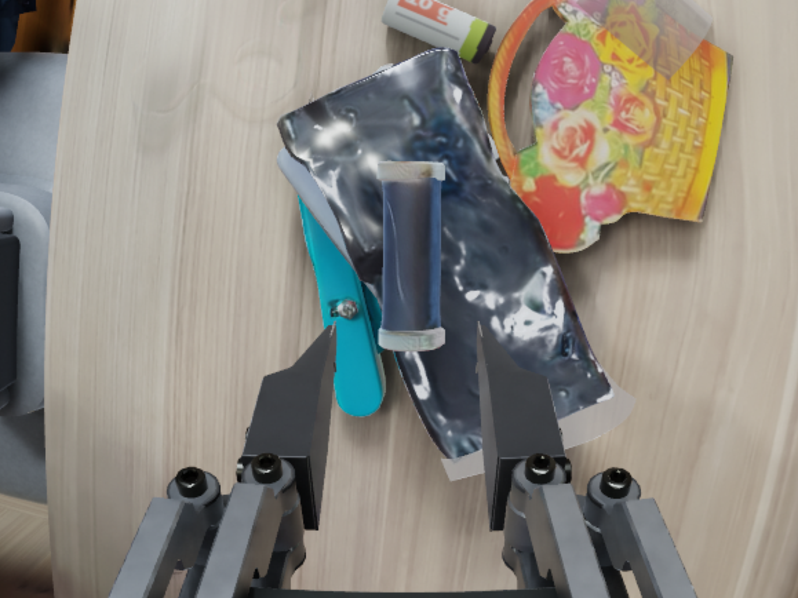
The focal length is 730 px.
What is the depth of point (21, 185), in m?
0.718
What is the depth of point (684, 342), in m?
0.269
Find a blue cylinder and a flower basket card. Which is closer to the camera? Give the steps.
Blue cylinder: at (415, 312), depth ≈ 21.3 cm
Flower basket card: at (605, 170), depth ≈ 25.4 cm
Comparison: 21.3 < 25.4
Answer: blue cylinder
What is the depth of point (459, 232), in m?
0.232
